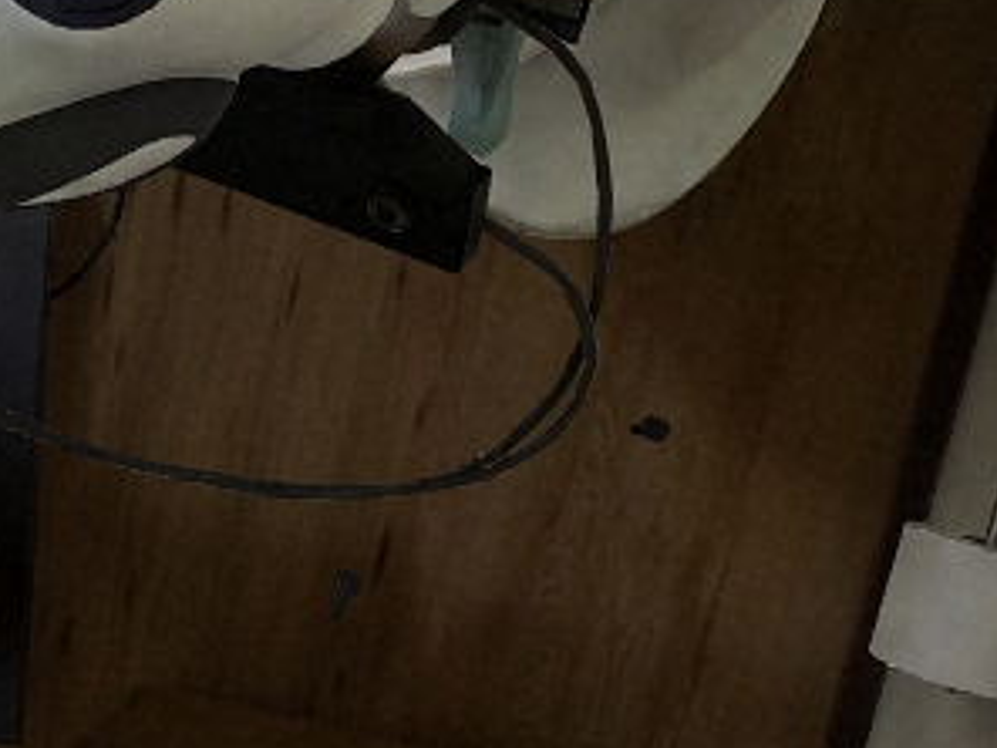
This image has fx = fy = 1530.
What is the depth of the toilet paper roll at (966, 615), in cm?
109.6
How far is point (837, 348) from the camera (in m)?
1.598
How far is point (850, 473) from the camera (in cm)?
161.3
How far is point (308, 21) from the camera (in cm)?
46.6
